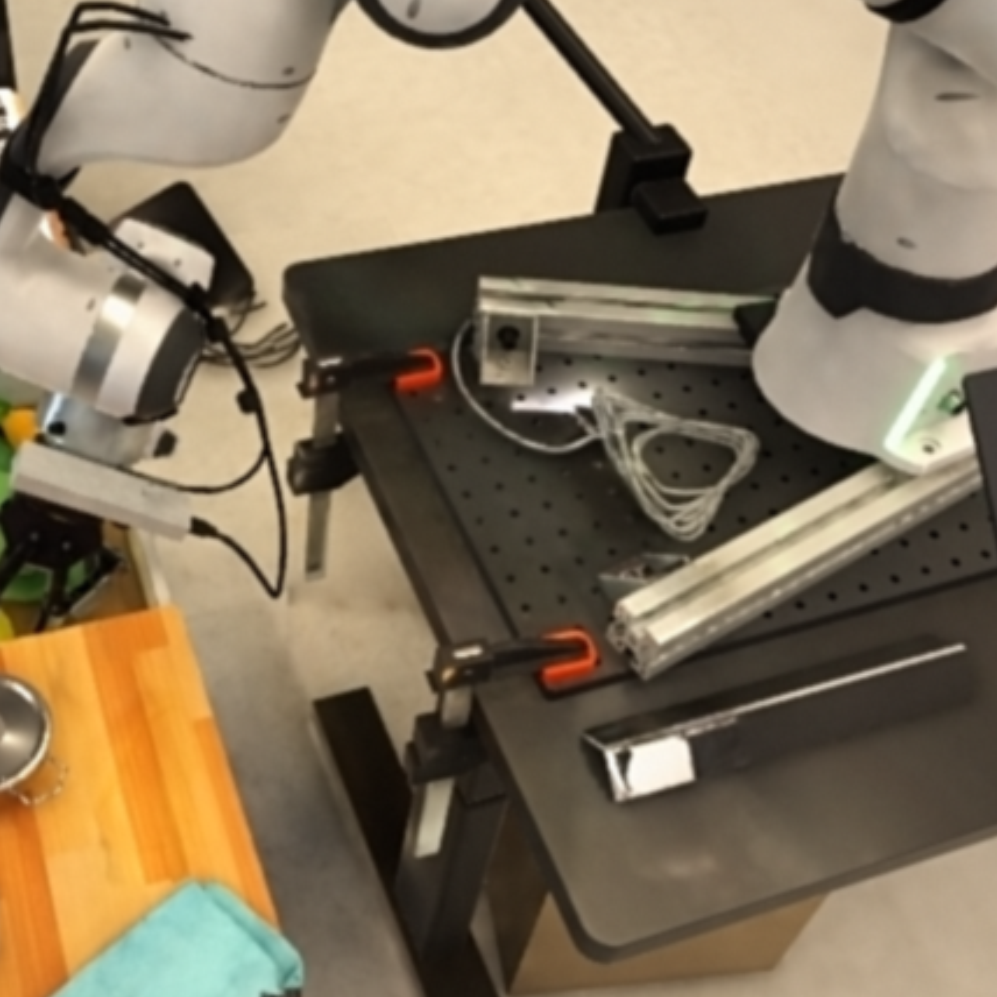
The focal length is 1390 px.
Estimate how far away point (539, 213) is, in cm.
238.7
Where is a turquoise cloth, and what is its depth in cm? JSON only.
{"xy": [215, 977], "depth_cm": 87.3}
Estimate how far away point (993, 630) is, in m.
0.939
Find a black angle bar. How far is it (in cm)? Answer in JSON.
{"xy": [737, 711], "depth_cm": 84.9}
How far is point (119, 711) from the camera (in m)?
1.011
